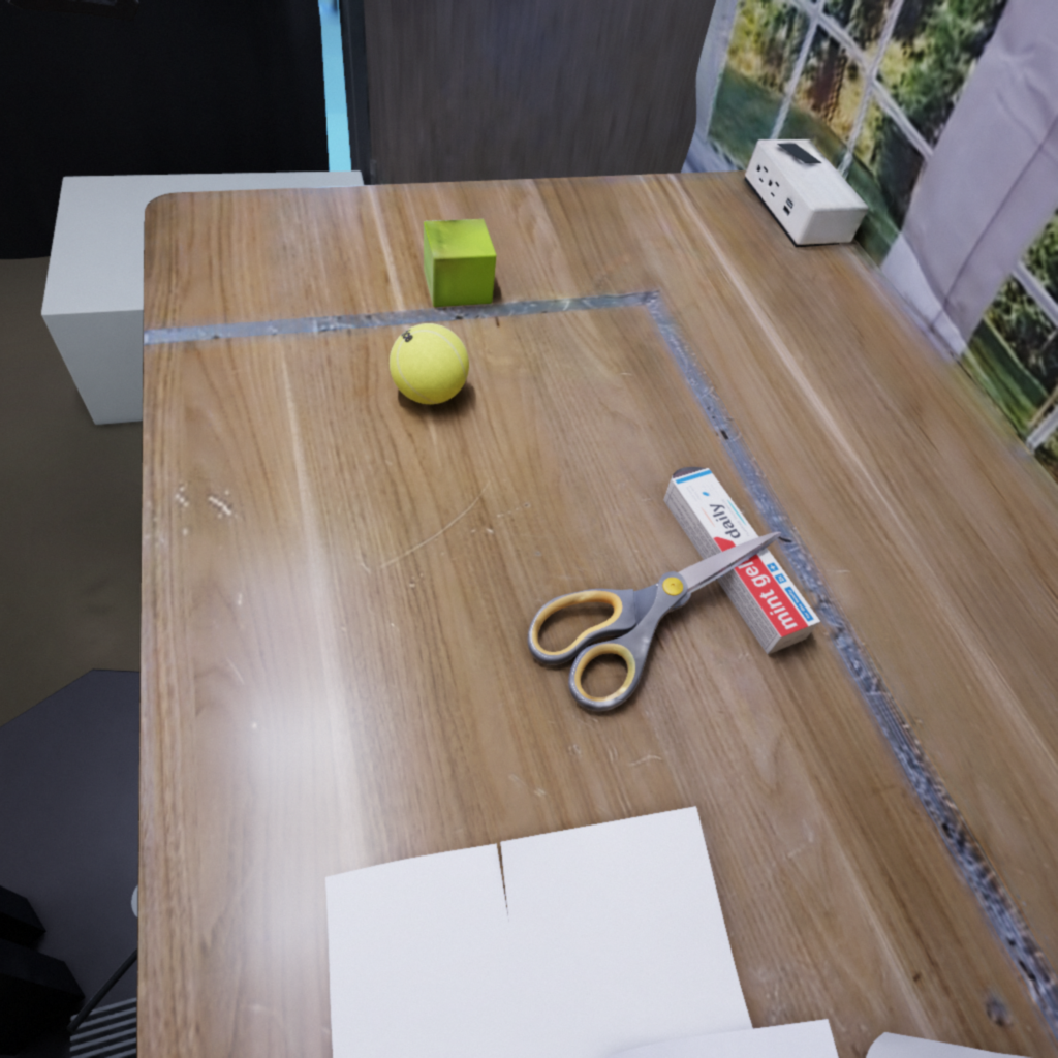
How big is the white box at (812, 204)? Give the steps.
Actual size ≈ 15.6 cm
Edges: (757, 141), (845, 242)
Apparent size = √((845 - 757)² + (242 - 141)²) = 134 px
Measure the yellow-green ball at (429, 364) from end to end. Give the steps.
Actual size ≈ 6.3 cm
Edges: (429, 323), (429, 403)
Apparent size = 403 - 323 = 80 px
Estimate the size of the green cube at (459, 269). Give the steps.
Actual size ≈ 7.6 cm
Edges: (458, 220), (461, 305)
Apparent size = √((461 - 458)² + (305 - 220)²) = 85 px
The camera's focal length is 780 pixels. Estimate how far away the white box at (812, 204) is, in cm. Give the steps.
Depth = focal length × actual size / apparent size = 780 × 15.6 / 134 = 90.8 cm
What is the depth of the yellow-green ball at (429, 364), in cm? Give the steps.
Depth = focal length × actual size / apparent size = 780 × 6.3 / 80 = 61.4 cm
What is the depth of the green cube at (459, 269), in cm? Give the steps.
Depth = focal length × actual size / apparent size = 780 × 7.6 / 85 = 69.7 cm
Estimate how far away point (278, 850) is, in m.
0.437
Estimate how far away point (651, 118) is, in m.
2.049
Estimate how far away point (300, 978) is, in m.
0.402
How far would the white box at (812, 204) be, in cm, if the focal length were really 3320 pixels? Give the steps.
Depth = focal length × actual size / apparent size = 3320 × 15.6 / 134 = 386.5 cm
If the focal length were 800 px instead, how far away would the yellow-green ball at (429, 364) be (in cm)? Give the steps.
Depth = focal length × actual size / apparent size = 800 × 6.3 / 80 = 63.0 cm
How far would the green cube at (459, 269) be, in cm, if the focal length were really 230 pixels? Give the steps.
Depth = focal length × actual size / apparent size = 230 × 7.6 / 85 = 20.6 cm
